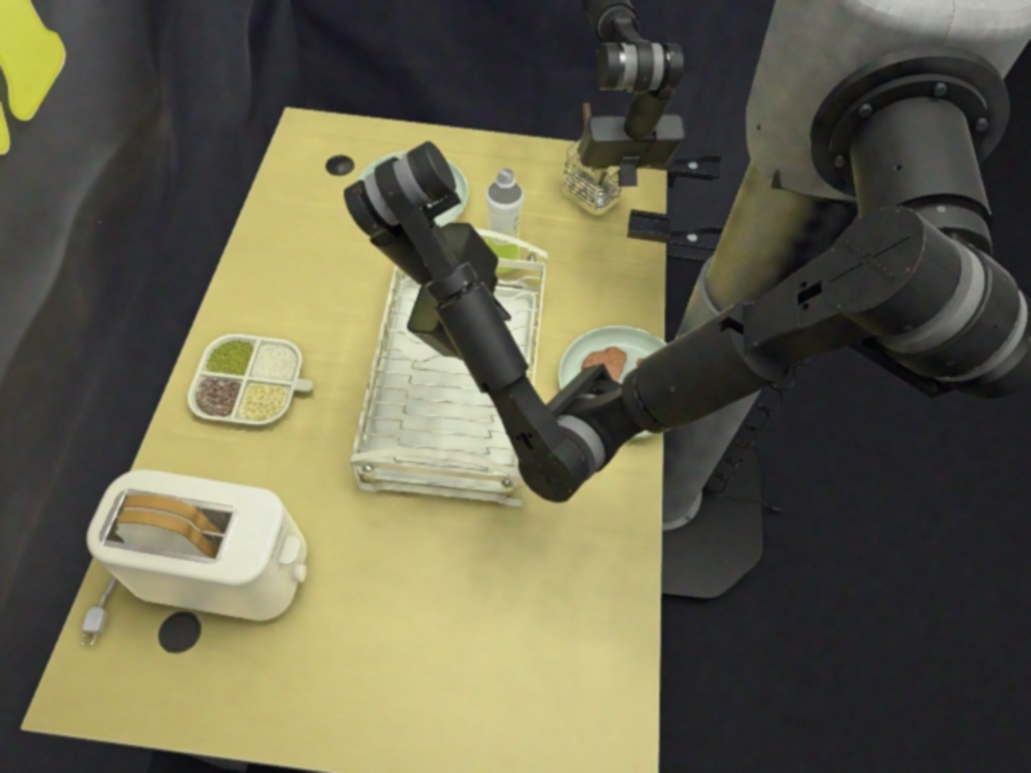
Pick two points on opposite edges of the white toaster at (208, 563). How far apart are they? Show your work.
Real size ≈ 25.1 cm
Opposite edges: (92, 556), (305, 569)
Size in the image = sqrt((305 - 92)^2 + (569 - 556)^2) = 213 px
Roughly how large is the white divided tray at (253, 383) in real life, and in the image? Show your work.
Real size ≈ 18.3 cm
Opposite edges: (196, 373), (312, 387)
Size in the image = sqrt((312 - 196)^2 + (387 - 373)^2) = 117 px
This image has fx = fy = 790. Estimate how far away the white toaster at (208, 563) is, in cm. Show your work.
Distance = focal length * real size / size in the image = 790 * 25.1 / 213 = 93.1 cm
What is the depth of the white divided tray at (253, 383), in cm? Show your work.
Distance = focal length * real size / size in the image = 790 * 18.3 / 117 = 123.6 cm
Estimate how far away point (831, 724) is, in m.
1.720
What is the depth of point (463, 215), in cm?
144.7
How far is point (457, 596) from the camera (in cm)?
108.4
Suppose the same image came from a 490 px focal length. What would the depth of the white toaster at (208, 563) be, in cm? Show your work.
Distance = focal length * real size / size in the image = 490 * 25.1 / 213 = 57.7 cm
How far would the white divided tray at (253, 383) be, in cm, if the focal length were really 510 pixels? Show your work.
Distance = focal length * real size / size in the image = 510 * 18.3 / 117 = 79.8 cm
